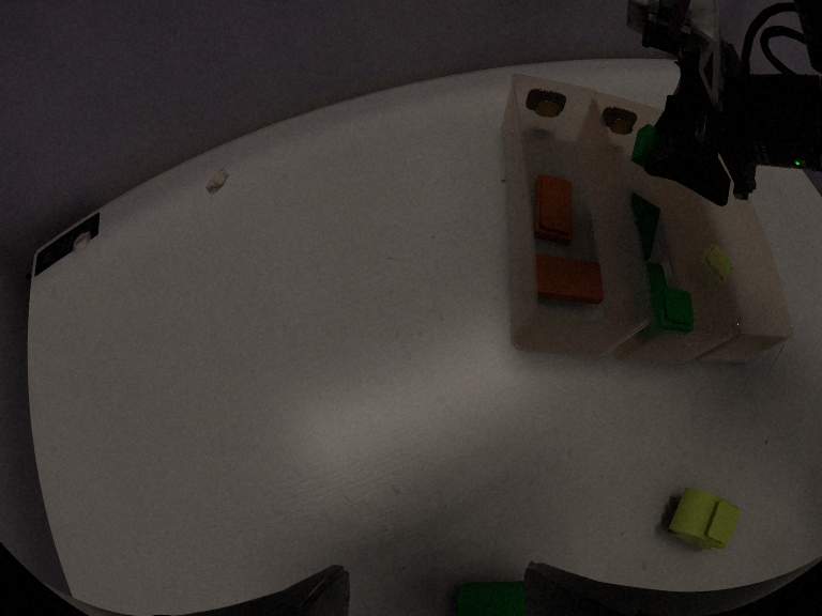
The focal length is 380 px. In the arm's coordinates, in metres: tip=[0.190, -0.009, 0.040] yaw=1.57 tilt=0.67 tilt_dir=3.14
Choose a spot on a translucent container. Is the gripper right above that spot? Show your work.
Translucent container: at (560, 143)
Spot straight below the gripper: (421, 511)
Offset right in the image ≈ 0.146 m
Offset up in the image ≈ 0.320 m
Image right, in the arm's axes = (cos(yaw), sin(yaw)) = (cos(1.57), sin(1.57)) = (0.001, 1.000)
Image up, in the arm's axes = (-sin(yaw), cos(yaw)) = (-1.000, 0.001)
Move = offset right * image right + offset up * image up = 0.146 * (0.001, 1.000) + 0.320 * (-1.000, 0.001) = (-0.320, 0.146) m
New position = tip + move = (0.190, -0.009) + (-0.320, 0.146) = (-0.130, 0.137) m
Distance to move = sqrt((-0.320)^2 + 0.146^2) = 0.352 m
Lined up (within 0.02 m)? 0.352 >= 0.02, so no
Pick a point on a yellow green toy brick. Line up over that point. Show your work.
Yellow green toy brick: at (696, 514)
Spot straight below the gripper: (421, 511)
Offset right in the image ≈ 0.184 m
Offset up in the image ≈ -0.025 m
Image right, in the arm's axes = (cos(yaw), sin(yaw)) = (cos(1.57), sin(1.57)) = (0.001, 1.000)
Image up, in the arm's axes = (-sin(yaw), cos(yaw)) = (-1.000, 0.001)
Move = offset right * image right + offset up * image up = 0.184 * (0.001, 1.000) + (-0.025) * (-1.000, 0.001) = (0.025, 0.184) m
New position = tip + move = (0.190, -0.009) + (0.025, 0.184) = (0.215, 0.175) m
Distance to move = sqrt(0.025^2 + 0.184^2) = 0.186 m
Lined up to begin with (within 0.02 m)? 0.186 >= 0.02, so no
